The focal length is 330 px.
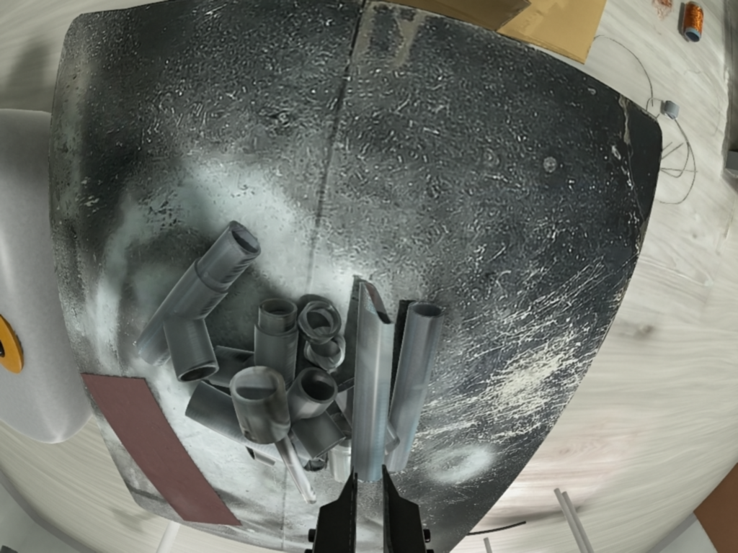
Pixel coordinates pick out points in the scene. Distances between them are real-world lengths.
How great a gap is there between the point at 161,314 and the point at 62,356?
0.29m

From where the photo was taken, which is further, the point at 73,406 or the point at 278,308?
the point at 73,406

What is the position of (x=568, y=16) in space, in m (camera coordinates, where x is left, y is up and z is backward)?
(-0.222, 0.289, -0.244)

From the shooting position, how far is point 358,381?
0.18m

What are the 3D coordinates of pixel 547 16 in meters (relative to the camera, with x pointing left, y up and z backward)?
(-0.198, 0.289, -0.255)

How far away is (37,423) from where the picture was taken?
27.7 cm

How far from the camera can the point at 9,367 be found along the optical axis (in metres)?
0.23

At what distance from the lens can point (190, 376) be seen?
0.18 meters

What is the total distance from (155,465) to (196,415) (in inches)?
6.86

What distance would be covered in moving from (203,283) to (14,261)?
295 millimetres

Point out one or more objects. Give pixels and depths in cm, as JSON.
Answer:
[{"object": "grey pipe ring", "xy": [329, 361], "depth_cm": 21.4}, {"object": "long grey pipe", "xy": [370, 467], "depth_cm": 17.9}, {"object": "brown sandpaper sheet", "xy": [169, 477], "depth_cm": 28.3}, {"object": "grey hollow cylinder", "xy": [259, 423], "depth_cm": 16.6}, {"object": "grey pipe tee fitting", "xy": [184, 318], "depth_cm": 17.8}]

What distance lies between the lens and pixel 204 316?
187 mm

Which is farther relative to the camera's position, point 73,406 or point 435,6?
point 73,406

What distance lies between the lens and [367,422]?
179 millimetres

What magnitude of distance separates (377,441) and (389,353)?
0.178 ft

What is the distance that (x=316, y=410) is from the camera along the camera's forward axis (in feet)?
0.63

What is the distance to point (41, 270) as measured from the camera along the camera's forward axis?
250 mm

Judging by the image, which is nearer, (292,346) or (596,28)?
(292,346)
